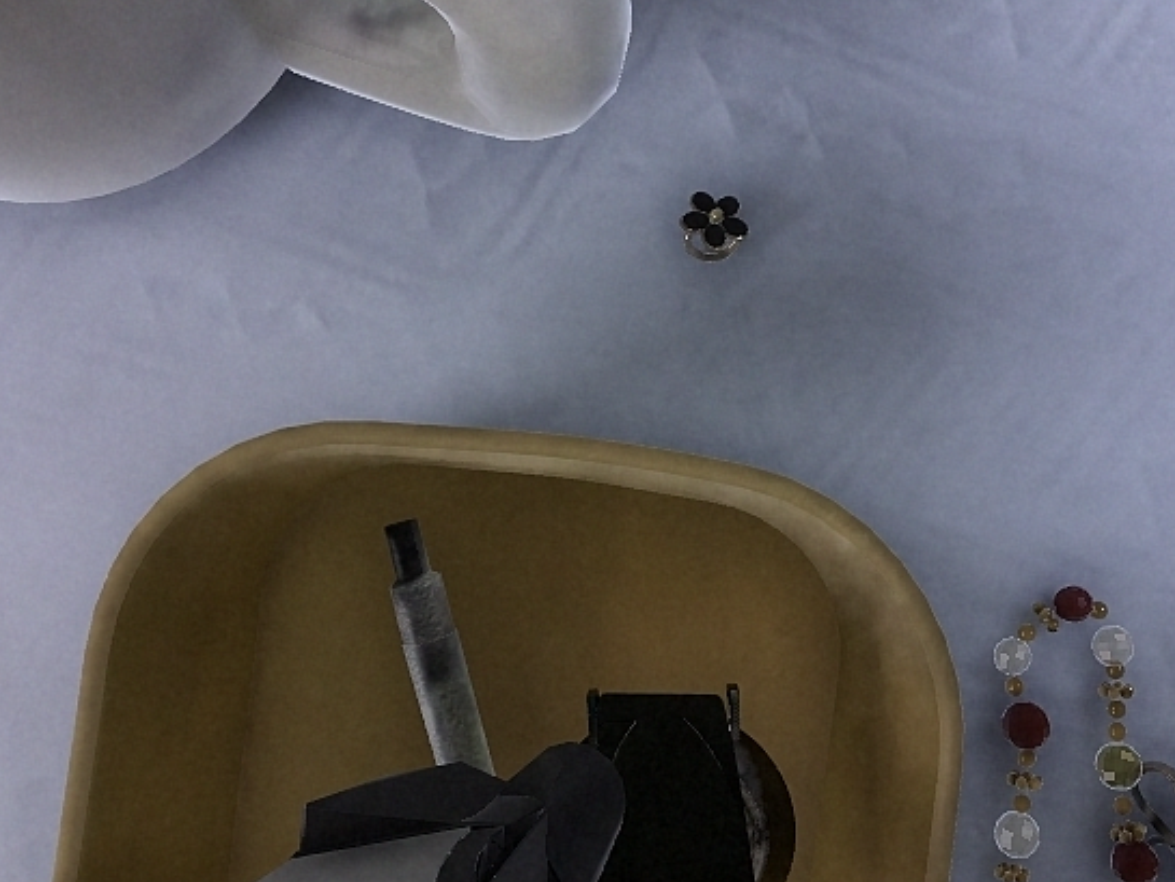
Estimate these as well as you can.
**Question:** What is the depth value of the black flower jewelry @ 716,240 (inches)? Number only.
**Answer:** 8

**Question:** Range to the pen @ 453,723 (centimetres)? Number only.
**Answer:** 20

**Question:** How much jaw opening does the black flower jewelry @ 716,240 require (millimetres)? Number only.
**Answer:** 12

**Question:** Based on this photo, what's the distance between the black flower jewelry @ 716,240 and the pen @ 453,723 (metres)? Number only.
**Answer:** 0.09

